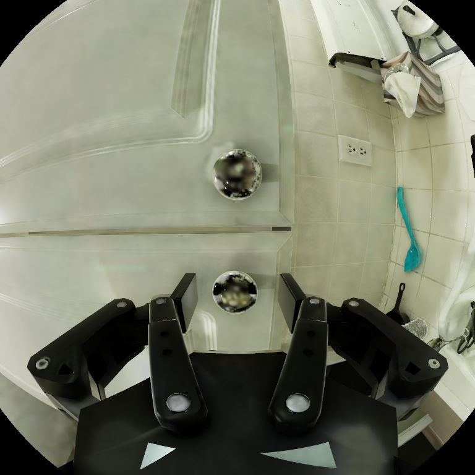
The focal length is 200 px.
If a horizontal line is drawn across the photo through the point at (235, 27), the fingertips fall below it.
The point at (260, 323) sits 47 mm from the gripper's fingertips.
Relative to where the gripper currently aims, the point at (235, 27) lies 2 mm left and 212 mm up.
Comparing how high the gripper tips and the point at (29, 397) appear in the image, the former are higher.
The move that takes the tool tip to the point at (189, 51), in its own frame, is 39 mm left, 184 mm up and 14 mm forward.
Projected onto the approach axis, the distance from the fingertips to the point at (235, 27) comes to 14 mm.
